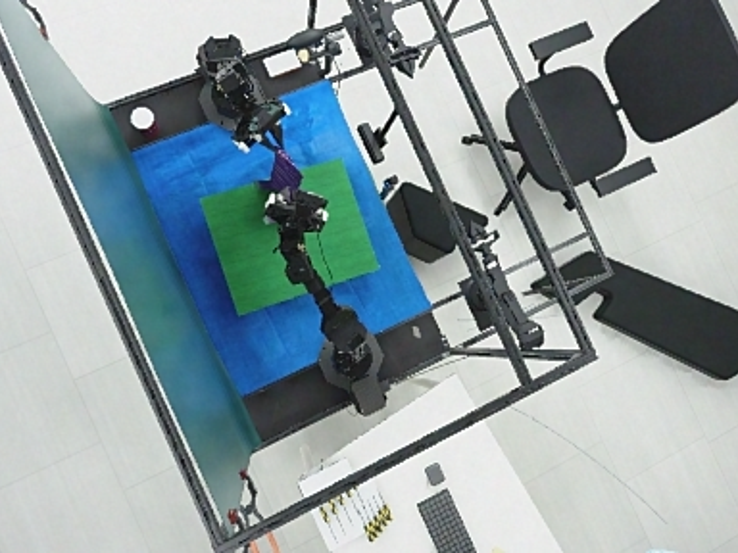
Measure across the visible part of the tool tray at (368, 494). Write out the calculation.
Actual span ≈ 21.7 cm
Opposite edges: (321, 533), (382, 503)
Span in the image = √((382 - 321)² + (533 - 503)²) = 68 px
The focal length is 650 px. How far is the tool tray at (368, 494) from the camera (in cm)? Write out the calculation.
Distance from the camera = focal length · actual span / span in the image = 650 · 21.7 / 68 = 207.4 cm
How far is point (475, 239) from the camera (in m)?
2.017
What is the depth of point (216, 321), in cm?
209.7
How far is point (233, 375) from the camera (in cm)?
208.6
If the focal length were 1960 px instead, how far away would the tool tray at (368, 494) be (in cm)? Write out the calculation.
Distance from the camera = focal length · actual span / span in the image = 1960 · 21.7 / 68 = 625.5 cm
